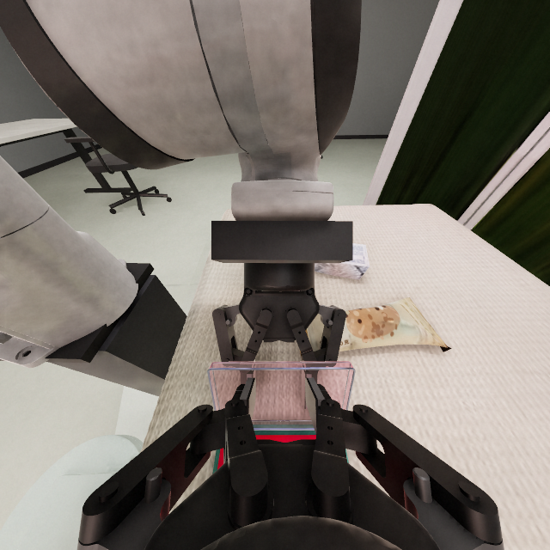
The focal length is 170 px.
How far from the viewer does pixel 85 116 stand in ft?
0.317

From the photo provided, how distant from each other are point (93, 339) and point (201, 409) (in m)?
0.236

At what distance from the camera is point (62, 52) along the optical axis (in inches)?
3.17

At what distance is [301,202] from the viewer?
0.101 metres

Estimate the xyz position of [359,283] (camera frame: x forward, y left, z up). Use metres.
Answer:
(0.310, -0.151, -0.015)

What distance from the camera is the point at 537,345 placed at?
0.770 ft

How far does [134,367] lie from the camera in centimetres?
29.5

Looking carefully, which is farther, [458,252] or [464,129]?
[464,129]

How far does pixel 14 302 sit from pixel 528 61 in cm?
87.9

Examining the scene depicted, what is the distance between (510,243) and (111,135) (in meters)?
0.751

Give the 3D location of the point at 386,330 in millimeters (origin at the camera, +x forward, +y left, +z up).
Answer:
(220, -141, -70)

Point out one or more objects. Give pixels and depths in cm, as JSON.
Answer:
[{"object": "beige snack packet", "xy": [378, 325], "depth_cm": 22.3}]

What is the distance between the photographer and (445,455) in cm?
16.7

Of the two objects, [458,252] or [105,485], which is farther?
[458,252]

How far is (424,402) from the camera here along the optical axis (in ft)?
0.636

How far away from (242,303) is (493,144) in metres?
0.658

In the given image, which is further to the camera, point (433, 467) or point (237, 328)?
point (237, 328)

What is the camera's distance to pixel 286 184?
3.97 inches
